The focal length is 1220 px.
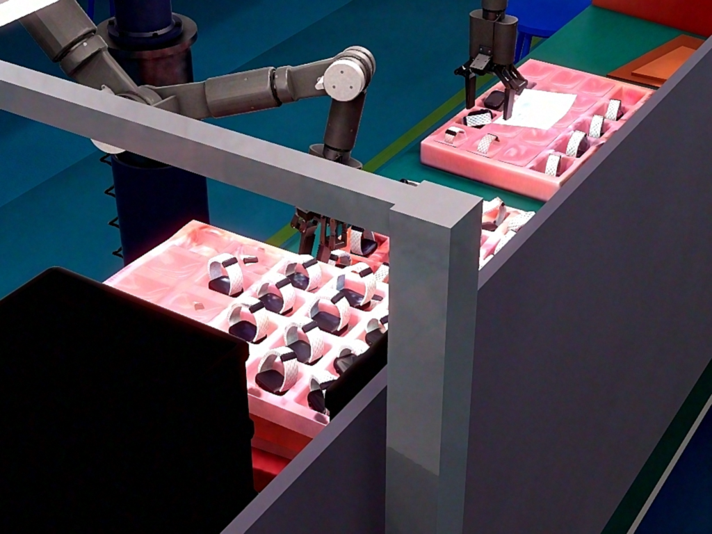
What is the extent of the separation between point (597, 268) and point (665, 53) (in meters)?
1.761

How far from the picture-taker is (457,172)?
92.57 inches

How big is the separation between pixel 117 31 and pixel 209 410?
106.3cm

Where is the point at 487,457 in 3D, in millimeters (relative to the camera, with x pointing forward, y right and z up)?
(1084, 116, -169)

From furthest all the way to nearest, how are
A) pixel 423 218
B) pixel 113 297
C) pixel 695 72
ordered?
pixel 113 297, pixel 695 72, pixel 423 218

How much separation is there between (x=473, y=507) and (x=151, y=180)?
133.8cm

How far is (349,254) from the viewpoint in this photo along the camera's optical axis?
2019 millimetres

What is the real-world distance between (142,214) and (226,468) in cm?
102.0

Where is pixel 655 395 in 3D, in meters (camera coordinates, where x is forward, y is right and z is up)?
(1.610, 0.394, -0.170)

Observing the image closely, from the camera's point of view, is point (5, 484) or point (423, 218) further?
point (5, 484)

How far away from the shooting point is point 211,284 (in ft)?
5.755

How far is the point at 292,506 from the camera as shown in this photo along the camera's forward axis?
77.7cm

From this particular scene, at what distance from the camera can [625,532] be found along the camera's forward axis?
1575mm

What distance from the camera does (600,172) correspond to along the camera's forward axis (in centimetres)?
111.9

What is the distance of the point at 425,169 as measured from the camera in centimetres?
237.8

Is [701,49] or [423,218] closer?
[423,218]

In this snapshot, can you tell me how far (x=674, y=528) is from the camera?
2.592m
